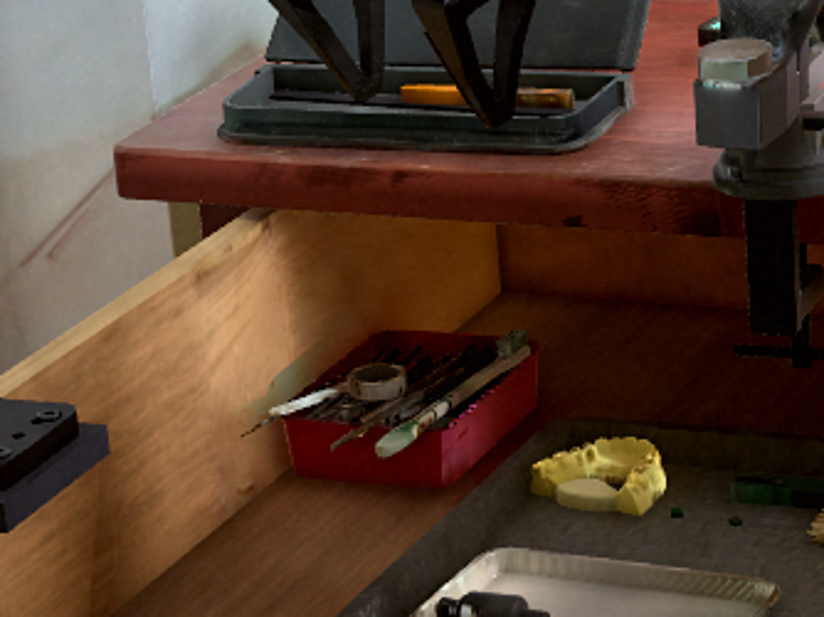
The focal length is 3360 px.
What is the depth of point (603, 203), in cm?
160.9
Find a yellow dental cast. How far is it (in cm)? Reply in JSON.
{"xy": [632, 470], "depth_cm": 164.5}
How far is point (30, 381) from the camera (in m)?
1.485
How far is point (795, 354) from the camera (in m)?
1.626
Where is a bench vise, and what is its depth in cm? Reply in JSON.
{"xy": [788, 154], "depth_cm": 155.1}
